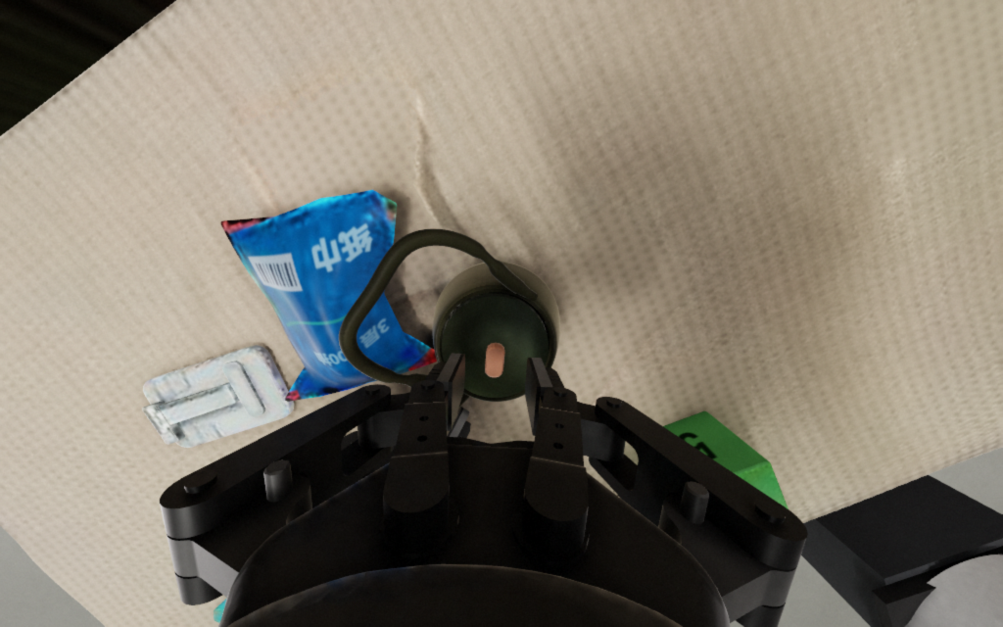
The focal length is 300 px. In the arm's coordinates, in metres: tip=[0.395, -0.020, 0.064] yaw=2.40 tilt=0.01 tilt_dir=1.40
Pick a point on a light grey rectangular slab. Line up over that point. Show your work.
Light grey rectangular slab: pixel (245, 392)
Where the gripper would land: (495, 366)
Offset right in the picture: about -0.204 m
Offset up in the picture: about -0.063 m
Picture right, in the arm's axes = (cos(yaw), sin(yaw)) = (cos(2.40), sin(2.40)) = (-0.737, 0.675)
Picture up, in the arm's axes = (-sin(yaw), cos(yaw)) = (-0.675, -0.737)
Move = offset right * picture right + offset up * picture up = -0.204 * (-0.737, 0.675) + (-0.063) * (-0.675, -0.737) = (0.193, -0.091) m
Goal = tip + move = (0.395, -0.020) + (0.193, -0.091) = (0.588, -0.111) m
Length of the move = sqrt(0.193^2 + (-0.091)^2) = 0.213 m
Lined up before moving (within 0.02 m)? 0.213 >= 0.02, so no
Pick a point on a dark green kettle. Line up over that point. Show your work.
Dark green kettle: pixel (507, 274)
Where the gripper would land: (495, 366)
Offset right in the picture: about 0.004 m
Offset up in the picture: about 0.051 m
Picture right, in the arm's axes = (cos(yaw), sin(yaw)) = (cos(2.40), sin(2.40)) = (-0.737, 0.675)
Picture up, in the arm's axes = (-sin(yaw), cos(yaw)) = (-0.675, -0.737)
Move = offset right * picture right + offset up * picture up = 0.004 * (-0.737, 0.675) + 0.051 * (-0.675, -0.737) = (-0.037, -0.035) m
Goal = tip + move = (0.395, -0.020) + (-0.037, -0.035) = (0.358, -0.055) m
Length of the move = sqrt((-0.037)^2 + (-0.035)^2) = 0.051 m
Lined up before moving (within 0.02 m)? 0.051 >= 0.02, so no
